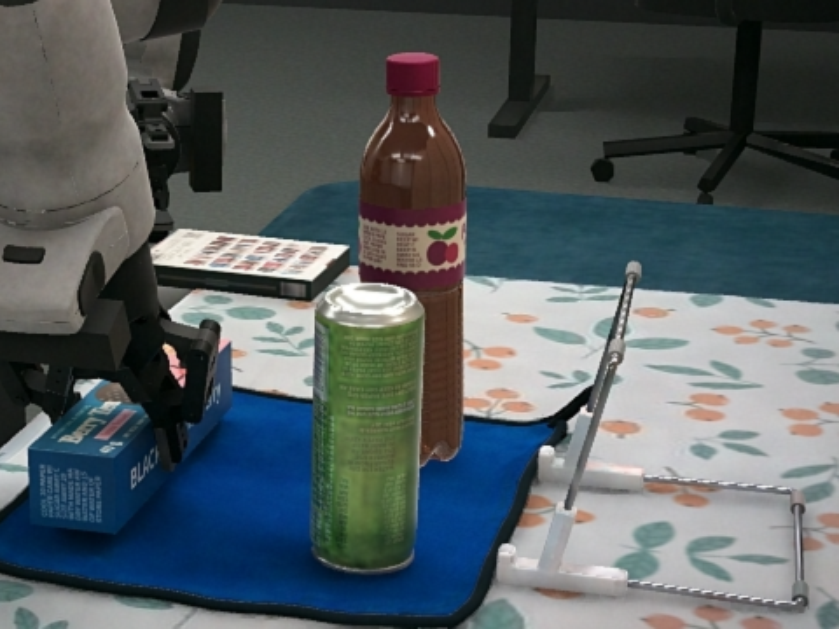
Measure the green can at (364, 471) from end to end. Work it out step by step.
True span ~ 15.3 cm
Endpoints: (361, 574), (371, 283)
Span in pixels = sqrt((371 - 361)**2 + (574 - 283)**2) = 291 px
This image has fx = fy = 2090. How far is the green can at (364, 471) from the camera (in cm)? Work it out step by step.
Distance = focal length * true span / span in pixels = 2090 * 15.3 / 291 = 109.9 cm
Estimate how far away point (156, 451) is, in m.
1.173
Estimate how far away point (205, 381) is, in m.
1.125
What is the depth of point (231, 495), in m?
1.200
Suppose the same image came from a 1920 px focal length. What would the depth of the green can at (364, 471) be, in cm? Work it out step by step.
Distance = focal length * true span / span in pixels = 1920 * 15.3 / 291 = 100.9 cm
